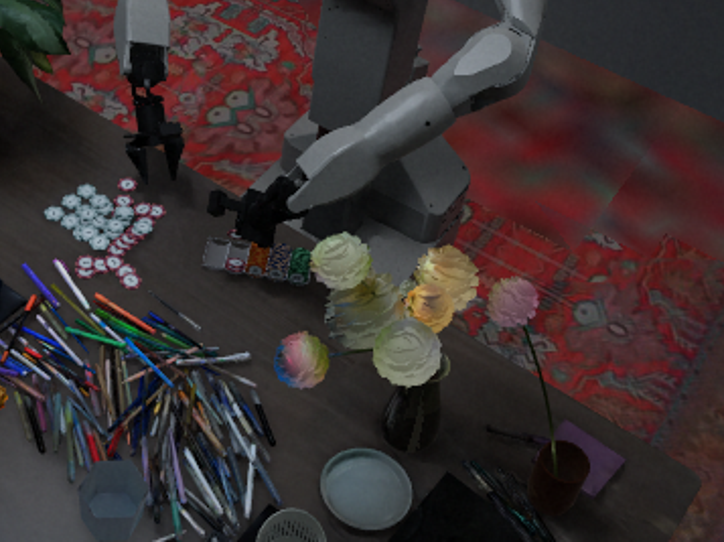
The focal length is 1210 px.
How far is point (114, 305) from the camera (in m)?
2.25
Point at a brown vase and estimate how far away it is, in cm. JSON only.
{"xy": [560, 492], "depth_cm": 196.9}
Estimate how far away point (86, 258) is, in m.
2.33
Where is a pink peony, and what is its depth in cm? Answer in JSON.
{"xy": [508, 303], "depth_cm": 194.3}
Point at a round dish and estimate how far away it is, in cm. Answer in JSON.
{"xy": [347, 492], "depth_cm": 202.8}
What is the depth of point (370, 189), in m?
3.12
